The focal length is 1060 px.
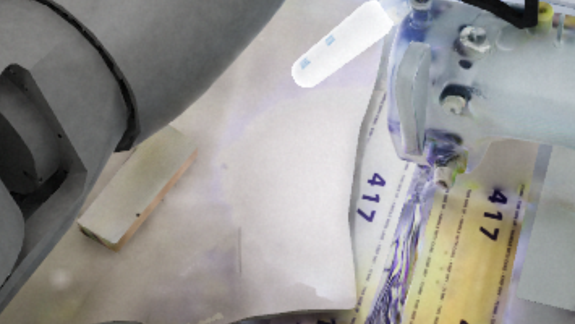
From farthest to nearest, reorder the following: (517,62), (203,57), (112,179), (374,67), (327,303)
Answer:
(374,67) > (112,179) > (327,303) > (517,62) > (203,57)

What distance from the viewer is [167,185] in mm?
1005

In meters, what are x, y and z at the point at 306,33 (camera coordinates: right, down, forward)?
(0.020, -0.134, 1.106)

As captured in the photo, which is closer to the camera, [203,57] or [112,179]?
[203,57]

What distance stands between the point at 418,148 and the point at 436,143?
0.138 ft

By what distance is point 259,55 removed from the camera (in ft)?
3.60

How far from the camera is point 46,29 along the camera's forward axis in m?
0.44

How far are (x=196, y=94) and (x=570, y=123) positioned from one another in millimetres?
394

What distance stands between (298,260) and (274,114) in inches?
6.62

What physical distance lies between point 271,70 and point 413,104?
1.018 feet

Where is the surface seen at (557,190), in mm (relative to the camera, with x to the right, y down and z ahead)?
(255, 27, 996)

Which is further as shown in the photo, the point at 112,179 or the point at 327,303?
the point at 112,179

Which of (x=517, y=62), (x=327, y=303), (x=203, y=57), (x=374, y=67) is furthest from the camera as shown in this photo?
(x=374, y=67)

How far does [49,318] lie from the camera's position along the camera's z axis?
0.97 metres

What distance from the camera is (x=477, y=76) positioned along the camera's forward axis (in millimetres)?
805

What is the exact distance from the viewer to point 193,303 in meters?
0.94

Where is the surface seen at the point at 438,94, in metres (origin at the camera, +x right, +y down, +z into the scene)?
(0.117, -0.052, 0.819)

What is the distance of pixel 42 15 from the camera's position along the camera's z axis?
0.44 meters

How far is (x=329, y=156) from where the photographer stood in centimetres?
101.4

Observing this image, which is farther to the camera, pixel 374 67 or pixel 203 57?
pixel 374 67

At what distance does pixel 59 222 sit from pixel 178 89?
0.08m

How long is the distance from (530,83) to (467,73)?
48 millimetres

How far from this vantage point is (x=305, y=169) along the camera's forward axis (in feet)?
3.31
